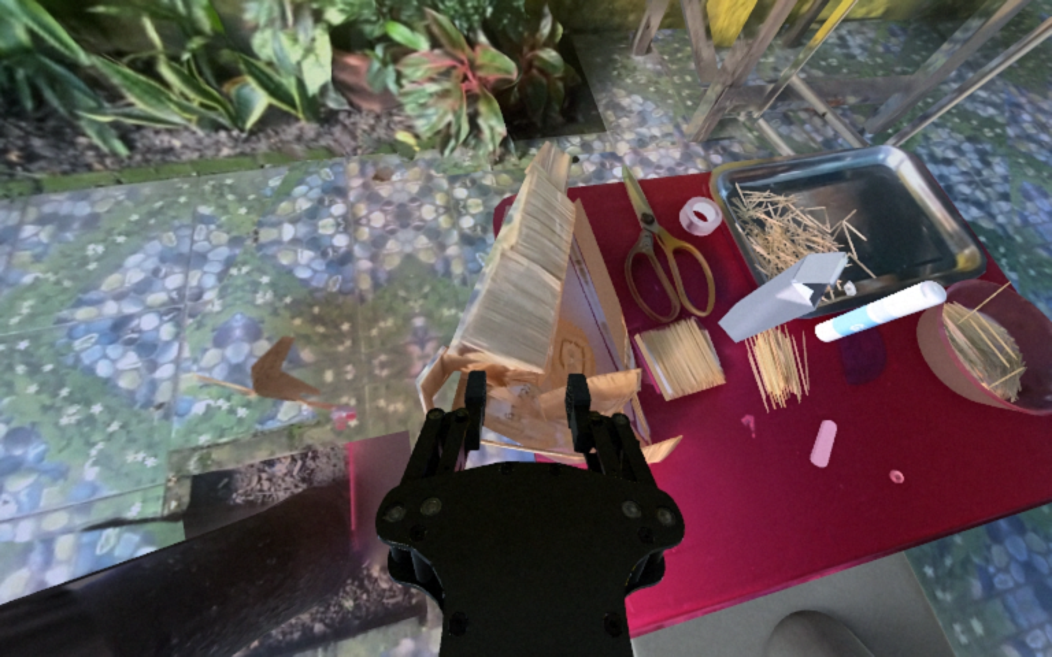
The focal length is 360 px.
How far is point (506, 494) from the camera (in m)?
0.110
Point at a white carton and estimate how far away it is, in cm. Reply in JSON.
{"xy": [748, 322], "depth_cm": 35.1}
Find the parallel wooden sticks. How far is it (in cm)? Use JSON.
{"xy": [688, 372], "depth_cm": 34.7}
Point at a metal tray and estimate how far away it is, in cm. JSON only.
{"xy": [903, 240], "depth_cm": 44.8}
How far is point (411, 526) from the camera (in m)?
0.100
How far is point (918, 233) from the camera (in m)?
0.455
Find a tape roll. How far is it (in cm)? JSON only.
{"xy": [717, 214], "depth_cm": 41.4}
